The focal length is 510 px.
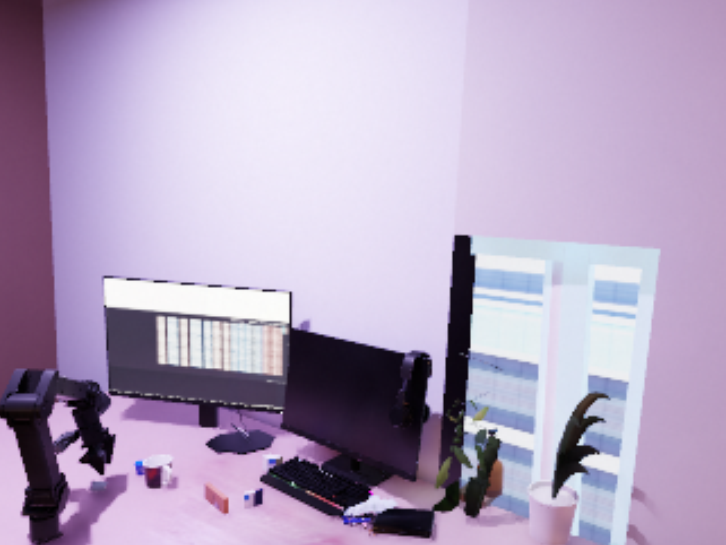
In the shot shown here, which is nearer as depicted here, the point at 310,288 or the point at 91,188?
the point at 310,288

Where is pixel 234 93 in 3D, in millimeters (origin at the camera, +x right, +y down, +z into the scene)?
(-459, -692, 2193)

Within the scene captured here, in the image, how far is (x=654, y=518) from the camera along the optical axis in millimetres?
1183

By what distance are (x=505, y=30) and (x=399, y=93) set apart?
38.6 centimetres

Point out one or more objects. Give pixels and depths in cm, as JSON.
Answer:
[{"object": "plant", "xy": [548, 530], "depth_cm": 127.3}, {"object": "monitor", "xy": [175, 360], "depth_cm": 208.7}, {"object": "black keyboard", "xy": [331, 487], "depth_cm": 157.8}]

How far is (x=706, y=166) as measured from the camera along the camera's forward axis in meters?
1.090

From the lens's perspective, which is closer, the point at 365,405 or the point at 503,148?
the point at 503,148

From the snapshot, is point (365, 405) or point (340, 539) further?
point (365, 405)

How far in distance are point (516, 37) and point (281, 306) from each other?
3.865 ft

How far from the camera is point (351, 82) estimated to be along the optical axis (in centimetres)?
179.4

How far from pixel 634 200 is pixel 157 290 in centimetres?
168.1

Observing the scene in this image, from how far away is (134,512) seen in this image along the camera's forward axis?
153.8 cm

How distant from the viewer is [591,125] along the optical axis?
4.156 ft

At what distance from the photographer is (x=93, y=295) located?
3027 mm

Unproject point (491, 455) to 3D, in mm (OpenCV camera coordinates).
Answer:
(390, 533, 1408)

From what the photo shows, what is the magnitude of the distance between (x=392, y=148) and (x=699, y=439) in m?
1.226

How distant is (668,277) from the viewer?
1.150 meters

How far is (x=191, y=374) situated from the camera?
2.075 meters
